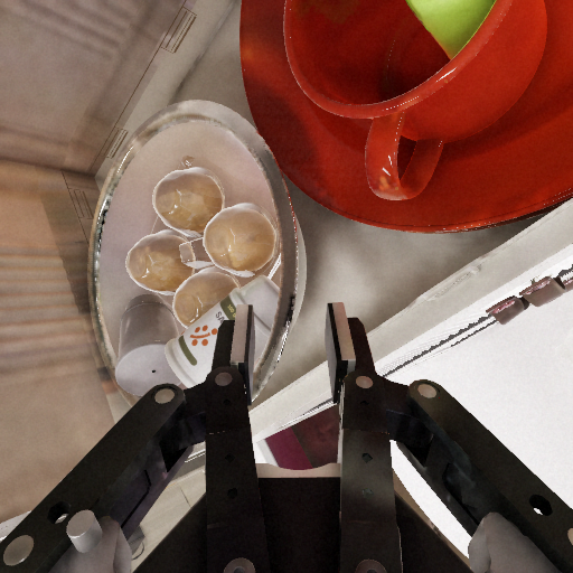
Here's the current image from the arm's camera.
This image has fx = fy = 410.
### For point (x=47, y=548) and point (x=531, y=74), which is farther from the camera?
Looks like point (x=531, y=74).

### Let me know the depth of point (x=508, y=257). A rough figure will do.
Approximately 6 inches.

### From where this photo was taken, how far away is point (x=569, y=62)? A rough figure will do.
It's about 7 inches away.

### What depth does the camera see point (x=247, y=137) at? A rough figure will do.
It's 8 inches away.

